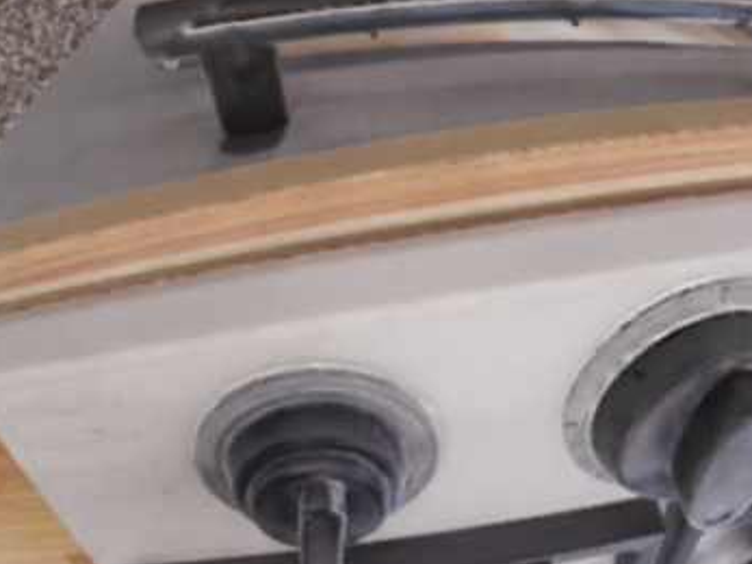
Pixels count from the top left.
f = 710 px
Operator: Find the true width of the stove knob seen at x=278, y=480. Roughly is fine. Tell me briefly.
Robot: The stove knob seen at x=278, y=480 is approximately 3 centimetres in width.
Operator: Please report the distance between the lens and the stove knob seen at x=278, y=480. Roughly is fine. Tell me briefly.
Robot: From the lens, the stove knob seen at x=278, y=480 is about 12 centimetres away.
